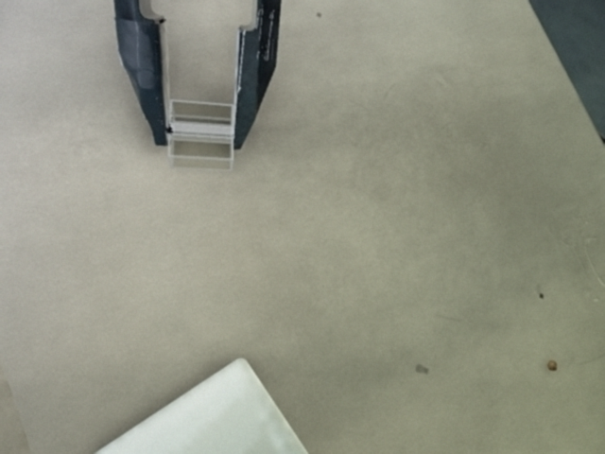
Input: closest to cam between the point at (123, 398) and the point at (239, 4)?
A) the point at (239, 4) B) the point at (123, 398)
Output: B
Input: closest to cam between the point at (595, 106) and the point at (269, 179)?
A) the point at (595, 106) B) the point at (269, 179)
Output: B
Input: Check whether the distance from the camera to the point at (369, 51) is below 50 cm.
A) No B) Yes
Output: B
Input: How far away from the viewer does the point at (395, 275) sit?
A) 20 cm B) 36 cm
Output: A
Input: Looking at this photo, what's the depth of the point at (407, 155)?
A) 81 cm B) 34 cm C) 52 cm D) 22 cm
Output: D
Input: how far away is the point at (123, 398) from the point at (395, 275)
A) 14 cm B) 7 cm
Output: A
